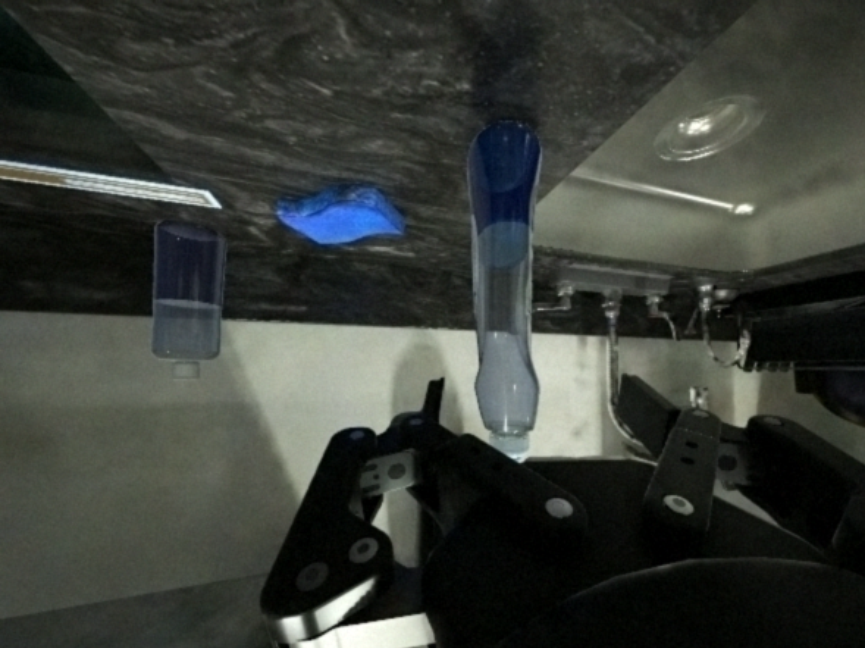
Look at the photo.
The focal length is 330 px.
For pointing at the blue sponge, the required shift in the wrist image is up.
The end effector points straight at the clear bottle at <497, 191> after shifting 1.1 cm to the left and 10.2 cm up.
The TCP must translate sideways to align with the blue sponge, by 17.1 cm to the left.
